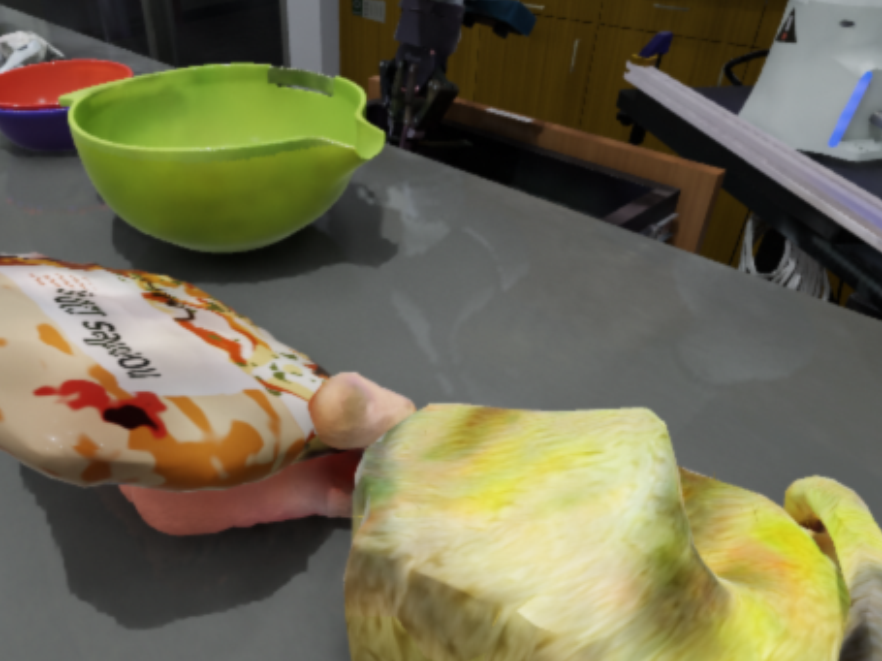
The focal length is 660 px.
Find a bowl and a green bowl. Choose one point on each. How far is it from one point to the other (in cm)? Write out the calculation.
Bowl: pixel (49, 136), depth: about 58.3 cm
Green bowl: pixel (173, 171), depth: about 35.5 cm
Offset in the image plane: about 18.5 cm
Depth offset = 58.3 - 35.5 = 22.8 cm
Straight-line distance = sqrt(offset in the image plane^2 + depth offset^2) = sqrt(18.5^2 + 22.8^2) = 29.4 cm
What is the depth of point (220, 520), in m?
0.243
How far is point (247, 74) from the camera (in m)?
0.505
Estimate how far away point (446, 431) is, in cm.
19.9
